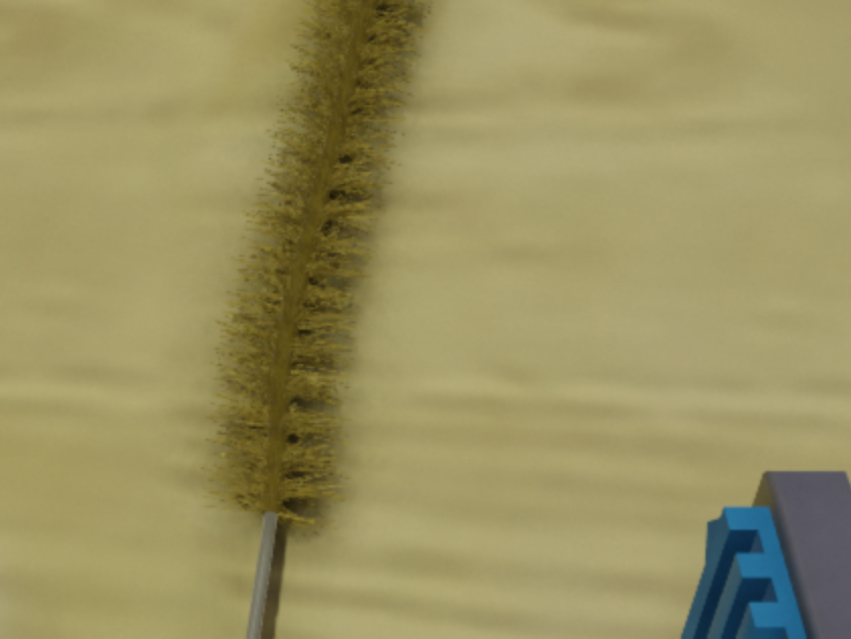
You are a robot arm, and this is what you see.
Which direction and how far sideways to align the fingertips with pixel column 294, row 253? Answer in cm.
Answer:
Right: 1.0 cm.
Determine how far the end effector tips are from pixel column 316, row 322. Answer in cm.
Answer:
~9.6 cm.
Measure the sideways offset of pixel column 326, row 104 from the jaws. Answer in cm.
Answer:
Right: 1.6 cm.
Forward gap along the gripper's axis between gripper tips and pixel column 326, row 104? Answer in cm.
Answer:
~11.4 cm.
